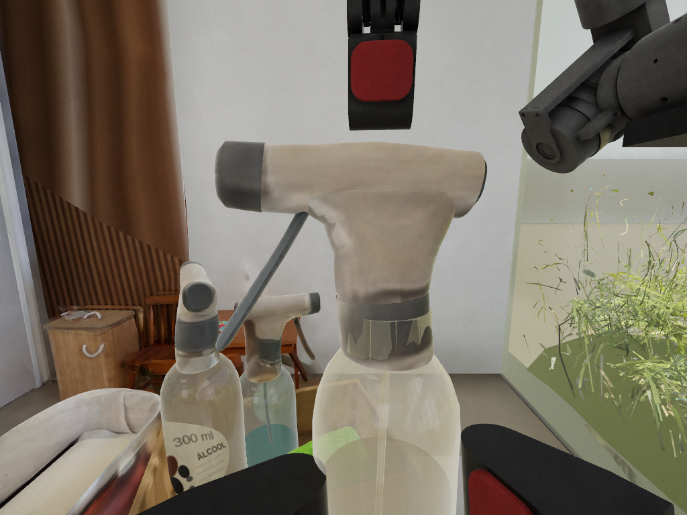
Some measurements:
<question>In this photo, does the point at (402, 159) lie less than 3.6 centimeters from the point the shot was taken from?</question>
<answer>No</answer>
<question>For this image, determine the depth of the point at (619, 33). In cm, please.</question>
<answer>I'd say 34.7 centimeters.</answer>
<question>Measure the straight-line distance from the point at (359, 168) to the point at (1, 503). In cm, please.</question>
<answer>It's about 46.0 centimeters.</answer>
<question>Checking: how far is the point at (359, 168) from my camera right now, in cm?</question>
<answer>That's 8.3 centimeters.</answer>
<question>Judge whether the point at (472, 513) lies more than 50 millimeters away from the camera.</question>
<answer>Yes</answer>
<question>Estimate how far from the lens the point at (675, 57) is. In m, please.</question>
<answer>0.255 meters, roughly.</answer>
